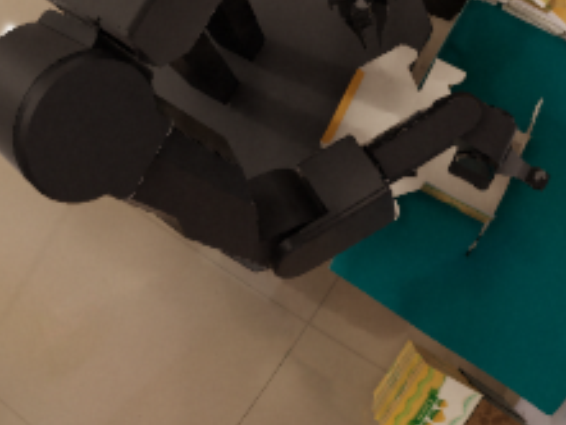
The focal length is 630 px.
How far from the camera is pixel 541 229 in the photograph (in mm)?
953

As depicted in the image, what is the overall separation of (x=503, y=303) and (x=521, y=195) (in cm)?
17.1

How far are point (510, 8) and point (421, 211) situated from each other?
372 mm

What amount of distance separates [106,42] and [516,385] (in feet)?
2.709

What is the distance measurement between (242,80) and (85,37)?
71.7 centimetres

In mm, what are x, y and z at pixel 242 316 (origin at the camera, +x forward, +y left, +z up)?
(1351, 86, -225)

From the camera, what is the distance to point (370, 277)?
0.980 meters

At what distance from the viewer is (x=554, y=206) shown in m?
0.952

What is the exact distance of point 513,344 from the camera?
3.113ft

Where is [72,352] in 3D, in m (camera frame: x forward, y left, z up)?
(1.388, 0.479, -0.336)

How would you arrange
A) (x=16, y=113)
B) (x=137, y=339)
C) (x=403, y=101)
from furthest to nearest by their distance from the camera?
(x=137, y=339), (x=403, y=101), (x=16, y=113)

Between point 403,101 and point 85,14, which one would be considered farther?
point 403,101

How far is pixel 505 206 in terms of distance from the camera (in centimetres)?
96.2

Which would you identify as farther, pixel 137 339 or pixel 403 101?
pixel 137 339

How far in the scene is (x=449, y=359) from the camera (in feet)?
4.256

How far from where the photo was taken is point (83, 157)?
0.442 m

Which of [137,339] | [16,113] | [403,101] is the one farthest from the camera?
[137,339]

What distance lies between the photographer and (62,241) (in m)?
1.405

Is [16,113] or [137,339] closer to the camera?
[16,113]

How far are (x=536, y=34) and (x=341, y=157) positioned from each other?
477 millimetres

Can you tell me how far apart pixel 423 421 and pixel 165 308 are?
62.3 centimetres

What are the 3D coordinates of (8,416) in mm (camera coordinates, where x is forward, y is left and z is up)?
(1398, 654, -523)

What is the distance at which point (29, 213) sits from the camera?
1418 millimetres
